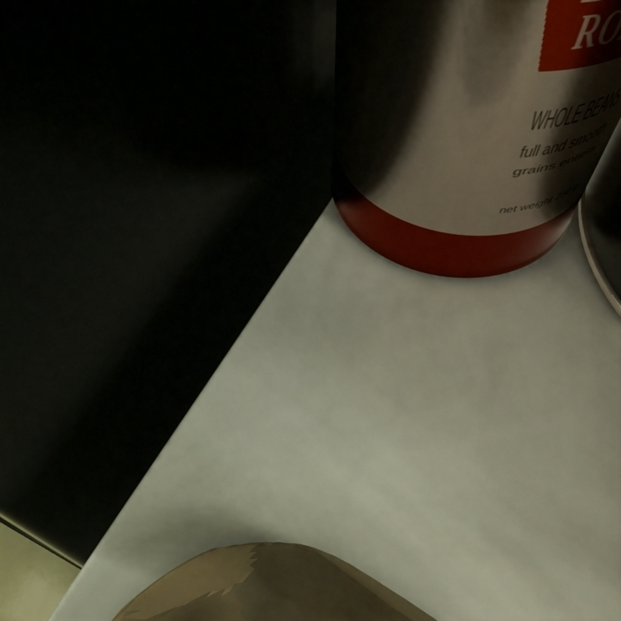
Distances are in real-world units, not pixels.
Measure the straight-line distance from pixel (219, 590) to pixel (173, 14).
~0.118 m

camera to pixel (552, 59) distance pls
~0.138 m

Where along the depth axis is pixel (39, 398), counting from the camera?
~0.141 m

